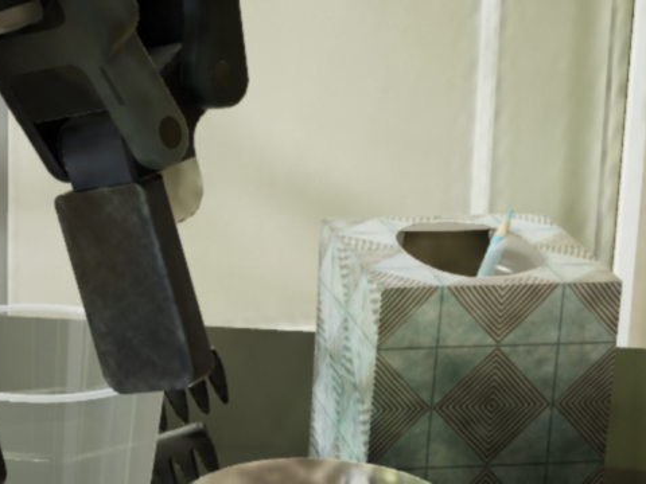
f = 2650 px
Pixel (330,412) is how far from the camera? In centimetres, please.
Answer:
roughly 125.3 centimeters
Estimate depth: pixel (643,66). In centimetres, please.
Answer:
roughly 213.9 centimeters
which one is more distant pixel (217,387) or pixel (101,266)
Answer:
pixel (217,387)
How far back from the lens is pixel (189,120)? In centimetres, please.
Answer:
roughly 47.9 centimeters
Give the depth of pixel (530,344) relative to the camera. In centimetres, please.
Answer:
roughly 119.0 centimeters
